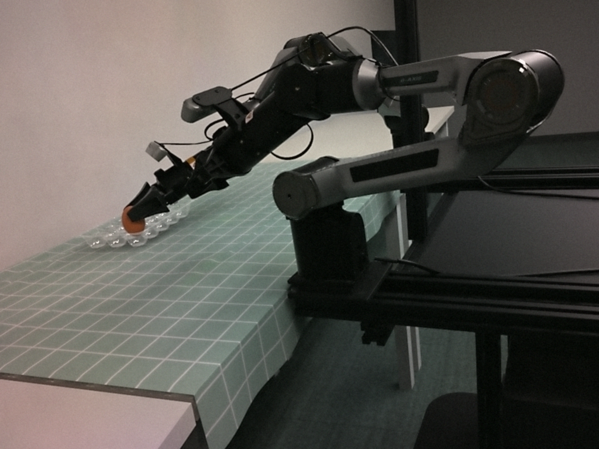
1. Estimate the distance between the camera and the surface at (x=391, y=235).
1620 mm.
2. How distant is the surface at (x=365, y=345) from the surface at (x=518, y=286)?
Around 1431 mm, point to point.
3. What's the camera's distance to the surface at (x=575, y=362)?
Approximately 893 mm.
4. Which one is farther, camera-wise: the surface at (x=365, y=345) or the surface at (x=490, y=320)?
That would be the surface at (x=365, y=345).
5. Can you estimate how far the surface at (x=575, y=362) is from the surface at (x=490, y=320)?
Just about 356 mm.
